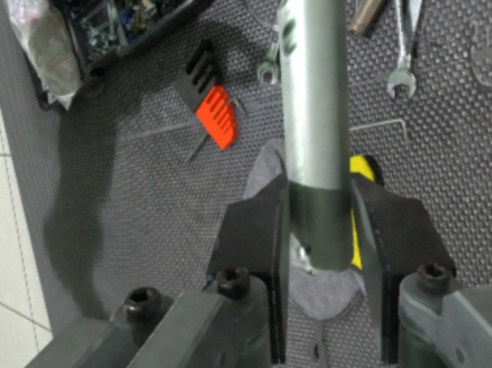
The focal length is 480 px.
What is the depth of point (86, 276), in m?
0.69
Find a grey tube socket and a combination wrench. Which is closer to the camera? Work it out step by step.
Grey tube socket: at (313, 187), depth ≈ 12.3 cm
Combination wrench: at (396, 78), depth ≈ 33.2 cm
Depths: 12.3 < 33.2
Answer: grey tube socket
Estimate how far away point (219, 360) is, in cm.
6.1
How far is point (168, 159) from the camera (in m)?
0.52
